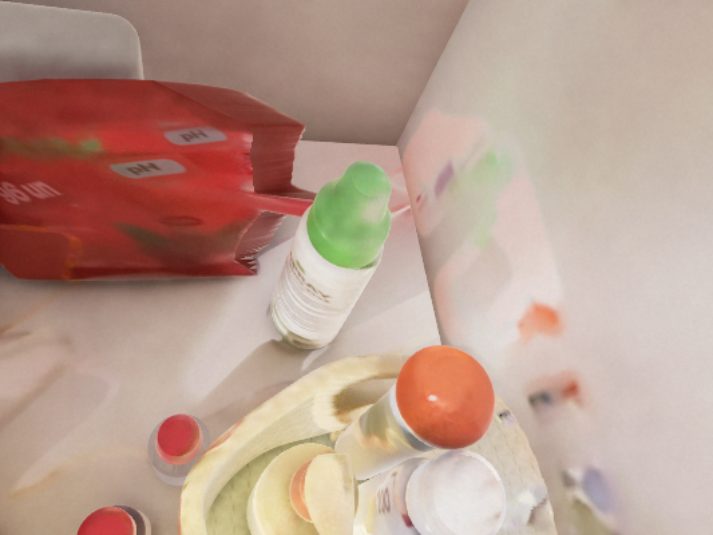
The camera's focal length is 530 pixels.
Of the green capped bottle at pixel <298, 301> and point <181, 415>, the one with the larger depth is the green capped bottle at pixel <298, 301>.
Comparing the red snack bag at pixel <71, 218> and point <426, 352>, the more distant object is the red snack bag at pixel <71, 218>.
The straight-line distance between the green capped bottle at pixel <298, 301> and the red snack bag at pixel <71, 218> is 14.5cm.
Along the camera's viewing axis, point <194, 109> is 26.6cm out.
